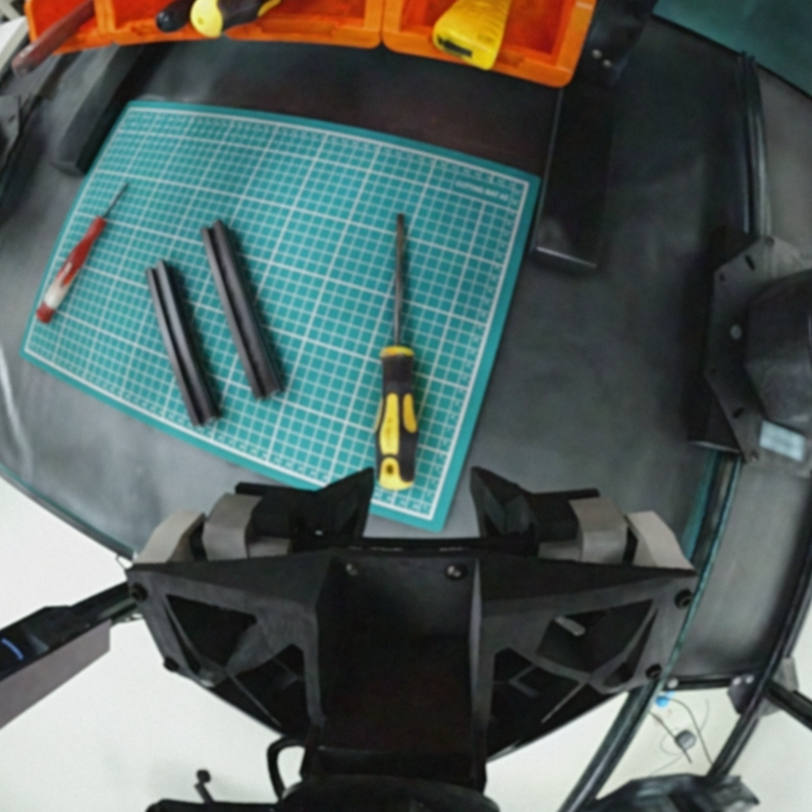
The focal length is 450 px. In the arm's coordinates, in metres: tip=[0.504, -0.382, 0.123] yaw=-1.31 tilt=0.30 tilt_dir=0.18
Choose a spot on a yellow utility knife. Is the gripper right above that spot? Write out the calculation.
Yellow utility knife: at (481, 15)
Going straight down, the gripper lands at: (421, 456)
Offset right in the image ~ 0.029 m
Offset up in the image ~ 0.230 m
Image right, in the arm's axes = (cos(yaw), sin(yaw)) = (cos(-1.31), sin(-1.31)) = (0.258, -0.966)
Image up, in the arm's axes = (-sin(yaw), cos(yaw)) = (0.966, 0.258)
Move = offset right * image right + offset up * image up = 0.029 * (0.258, -0.966) + 0.230 * (0.966, 0.258) = (0.230, 0.031) m
Target = tip + move = (0.504, -0.382) + (0.230, 0.031) = (0.734, -0.351) m
Distance to move = sqrt(0.230**2 + 0.031**2) = 0.232 m
Lined up (within 0.02 m)? 0.232 >= 0.02, so no
